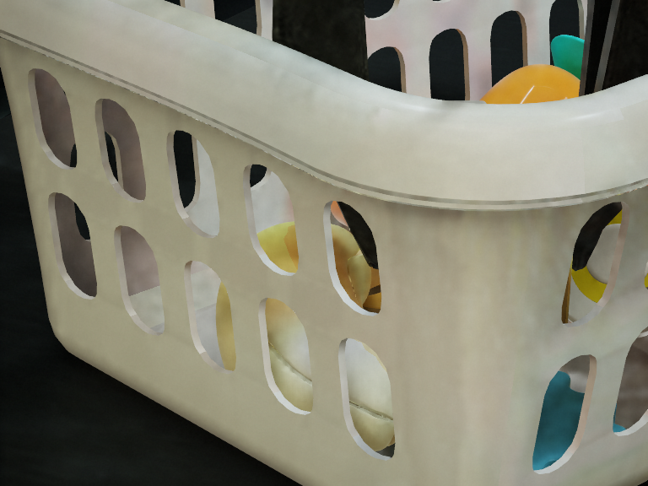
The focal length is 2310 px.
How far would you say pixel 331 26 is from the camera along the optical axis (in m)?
0.490

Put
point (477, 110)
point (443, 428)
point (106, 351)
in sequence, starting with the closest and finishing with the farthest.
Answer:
point (477, 110) → point (443, 428) → point (106, 351)

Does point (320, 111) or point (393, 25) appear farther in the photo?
point (393, 25)

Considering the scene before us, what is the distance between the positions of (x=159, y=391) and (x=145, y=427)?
1.2 cm

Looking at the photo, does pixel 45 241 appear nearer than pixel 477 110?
No

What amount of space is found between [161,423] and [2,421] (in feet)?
0.122

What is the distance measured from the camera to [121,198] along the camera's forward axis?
50.7 centimetres

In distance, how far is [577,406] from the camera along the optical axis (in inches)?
20.38

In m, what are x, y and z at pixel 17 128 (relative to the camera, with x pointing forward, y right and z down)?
(0.531, -0.071, -0.026)

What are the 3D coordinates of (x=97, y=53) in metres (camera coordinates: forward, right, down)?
(0.463, -0.045, -0.038)

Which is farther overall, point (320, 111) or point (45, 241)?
point (45, 241)

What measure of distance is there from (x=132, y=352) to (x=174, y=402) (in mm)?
16

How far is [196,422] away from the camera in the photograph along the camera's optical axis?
52.6cm

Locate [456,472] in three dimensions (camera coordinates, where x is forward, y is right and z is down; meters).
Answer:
(0.461, 0.026, 0.046)

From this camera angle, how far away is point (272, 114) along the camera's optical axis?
0.428 metres

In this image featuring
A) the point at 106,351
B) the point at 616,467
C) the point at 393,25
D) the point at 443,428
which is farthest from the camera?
the point at 393,25

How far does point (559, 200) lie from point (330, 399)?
88 mm

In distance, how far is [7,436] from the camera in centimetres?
53.1

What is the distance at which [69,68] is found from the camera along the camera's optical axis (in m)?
0.500

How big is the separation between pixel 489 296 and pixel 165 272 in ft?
0.310

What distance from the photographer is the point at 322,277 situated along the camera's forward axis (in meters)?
0.462

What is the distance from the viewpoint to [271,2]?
1.953ft

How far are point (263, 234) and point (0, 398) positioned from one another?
7.4 cm
